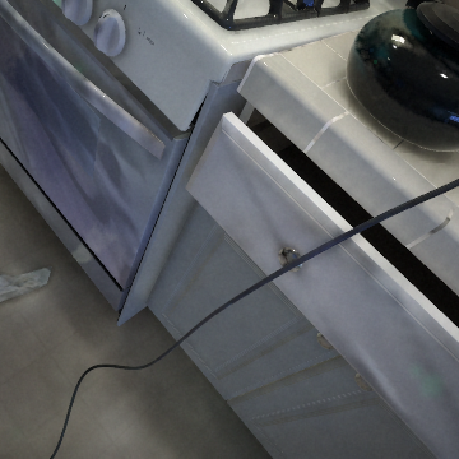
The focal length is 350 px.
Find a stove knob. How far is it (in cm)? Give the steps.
Position in the image: (116, 33)
Endpoints: (93, 32), (126, 32)
Span in pixels = 126 - 93 = 33 px
Real span ≈ 4.2 cm
Depth = focal length × real span / span in pixels = 350 × 4.2 / 33 = 44.5 cm
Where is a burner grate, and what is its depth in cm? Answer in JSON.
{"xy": [304, 5], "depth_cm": 55.0}
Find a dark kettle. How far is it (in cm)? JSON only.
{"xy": [449, 55], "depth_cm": 36.1}
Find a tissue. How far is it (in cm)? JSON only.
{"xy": [31, 281], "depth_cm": 108.0}
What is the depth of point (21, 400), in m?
0.919
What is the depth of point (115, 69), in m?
0.527
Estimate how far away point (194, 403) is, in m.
1.050
